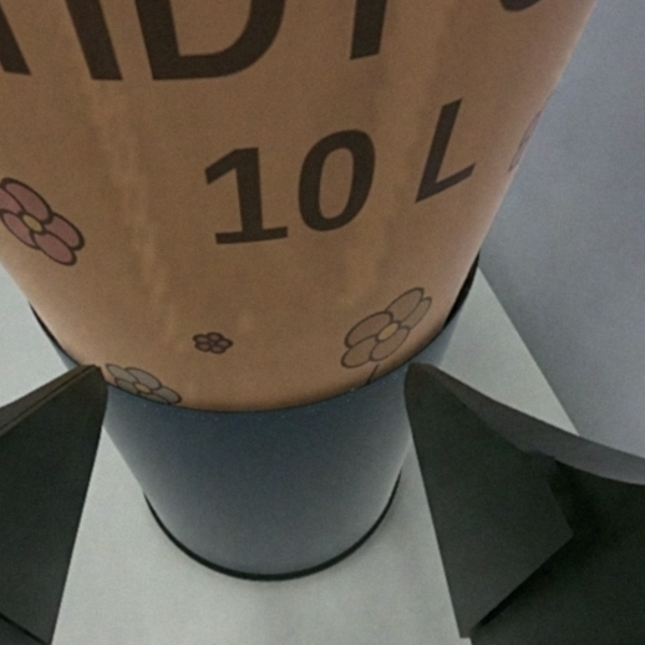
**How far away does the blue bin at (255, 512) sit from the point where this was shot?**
285 millimetres

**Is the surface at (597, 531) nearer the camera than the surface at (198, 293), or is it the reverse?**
The surface at (597, 531)

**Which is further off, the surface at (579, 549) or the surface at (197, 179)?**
The surface at (197, 179)

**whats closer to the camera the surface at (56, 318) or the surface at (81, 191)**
The surface at (81, 191)

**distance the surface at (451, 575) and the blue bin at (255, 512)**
179 millimetres

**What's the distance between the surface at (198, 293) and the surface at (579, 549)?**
104 millimetres

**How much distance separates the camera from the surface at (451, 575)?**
126 millimetres

